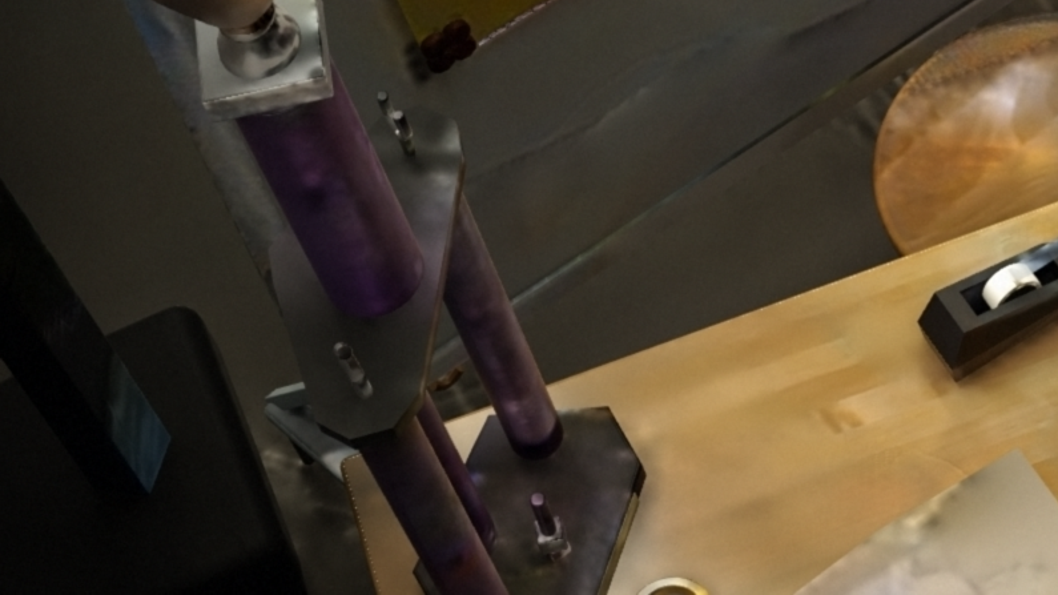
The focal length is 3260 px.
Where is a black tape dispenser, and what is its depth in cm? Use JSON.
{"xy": [990, 304], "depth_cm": 243.9}
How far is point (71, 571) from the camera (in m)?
3.452
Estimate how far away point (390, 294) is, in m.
2.035
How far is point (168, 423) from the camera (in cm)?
353.1
